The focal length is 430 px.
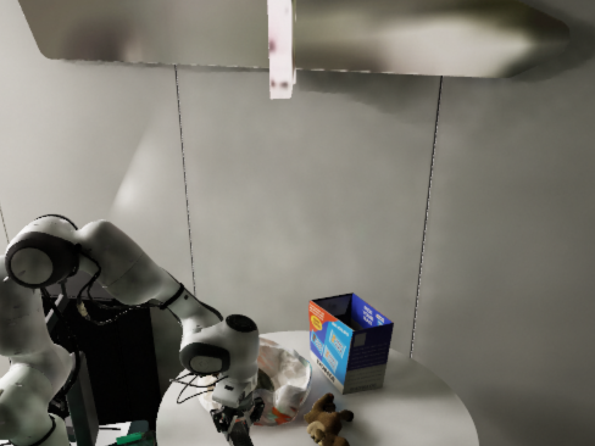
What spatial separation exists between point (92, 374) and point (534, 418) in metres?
1.957

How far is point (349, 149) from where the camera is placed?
5.697 ft

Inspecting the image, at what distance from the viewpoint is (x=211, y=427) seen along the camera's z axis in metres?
1.149

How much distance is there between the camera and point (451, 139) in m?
1.690

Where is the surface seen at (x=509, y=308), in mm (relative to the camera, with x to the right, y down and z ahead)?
(836, 354, 1822)

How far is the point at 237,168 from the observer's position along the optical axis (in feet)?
5.916

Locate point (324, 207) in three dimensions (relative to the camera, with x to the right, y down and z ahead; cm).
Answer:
(10.3, -5.7, 180.3)

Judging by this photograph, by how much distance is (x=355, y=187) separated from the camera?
1.769 m

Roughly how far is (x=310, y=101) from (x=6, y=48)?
1330 millimetres

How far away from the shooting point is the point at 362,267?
1.848 meters

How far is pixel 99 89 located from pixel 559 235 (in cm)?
190.0

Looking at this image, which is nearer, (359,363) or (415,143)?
(359,363)

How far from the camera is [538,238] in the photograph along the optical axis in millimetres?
1743

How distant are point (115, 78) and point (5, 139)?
0.648 m

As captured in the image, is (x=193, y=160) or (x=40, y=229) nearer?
(x=40, y=229)

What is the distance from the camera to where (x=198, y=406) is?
1232 millimetres

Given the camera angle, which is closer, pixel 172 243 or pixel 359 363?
pixel 359 363
